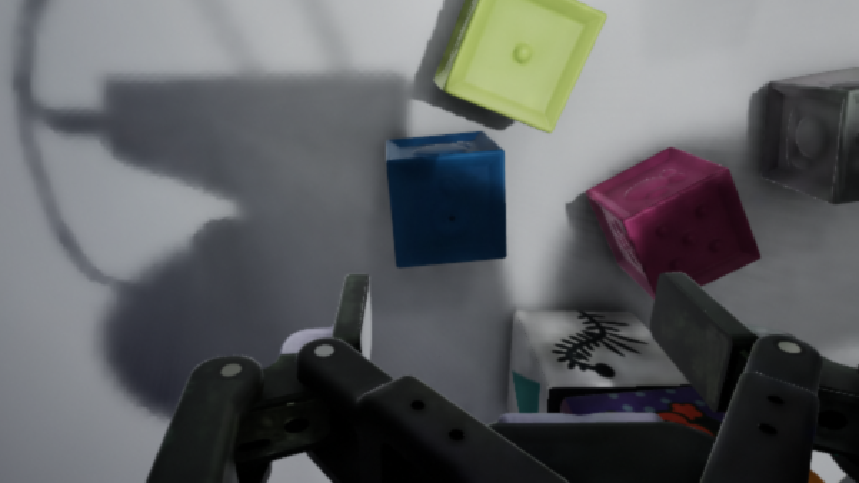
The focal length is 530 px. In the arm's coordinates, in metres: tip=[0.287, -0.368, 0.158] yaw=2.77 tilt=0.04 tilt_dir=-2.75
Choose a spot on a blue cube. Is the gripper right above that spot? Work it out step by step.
Blue cube: pixel (428, 227)
Spot straight below the gripper: (465, 204)
Offset right in the picture ≈ -0.018 m
Offset up in the picture ≈ -0.012 m
Picture right, in the arm's axes = (cos(yaw), sin(yaw)) = (cos(2.77), sin(2.77)) = (-0.932, 0.363)
Picture up, in the arm's axes = (-sin(yaw), cos(yaw)) = (-0.363, -0.932)
Move = offset right × picture right + offset up × picture up = -0.018 × (-0.932, 0.363) + (-0.012) × (-0.363, -0.932) = (0.021, 0.005) m
Goal = tip + move = (0.287, -0.368) + (0.021, 0.005) = (0.308, -0.363) m
Distance to move = √(0.021² + 0.005²) = 0.022 m
Lined up (within 0.02 m)? 0.022 ≥ 0.02, so no
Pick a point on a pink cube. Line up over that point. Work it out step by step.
Pink cube: pixel (642, 215)
Spot straight below the gripper: (465, 204)
Offset right in the picture ≈ 0.084 m
Offset up in the picture ≈ -0.007 m
Picture right, in the arm's axes = (cos(yaw), sin(yaw)) = (cos(2.77), sin(2.77)) = (-0.932, 0.363)
Picture up, in the arm's axes = (-sin(yaw), cos(yaw)) = (-0.363, -0.932)
Move = offset right × picture right + offset up × picture up = 0.084 × (-0.932, 0.363) + (-0.007) × (-0.363, -0.932) = (-0.076, 0.037) m
Goal = tip + move = (0.287, -0.368) + (-0.076, 0.037) = (0.211, -0.331) m
Distance to move = √((-0.076)² + 0.037²) = 0.085 m
Lined up to begin with (within 0.02 m)? 0.085 ≥ 0.02, so no
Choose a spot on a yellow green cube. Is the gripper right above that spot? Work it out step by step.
Yellow green cube: pixel (549, 33)
Spot straight below the gripper: (465, 204)
Offset right in the picture ≈ 0.033 m
Offset up in the picture ≈ 0.075 m
Picture right, in the arm's axes = (cos(yaw), sin(yaw)) = (cos(2.77), sin(2.77)) = (-0.932, 0.363)
Picture up, in the arm's axes = (-sin(yaw), cos(yaw)) = (-0.363, -0.932)
Move = offset right × picture right + offset up × picture up = 0.033 × (-0.932, 0.363) + 0.075 × (-0.363, -0.932) = (-0.058, -0.058) m
Goal = tip + move = (0.287, -0.368) + (-0.058, -0.058) = (0.229, -0.426) m
Distance to move = √((-0.058)² + (-0.058)²) = 0.082 m
Lined up (within 0.02 m)? 0.082 ≥ 0.02, so no
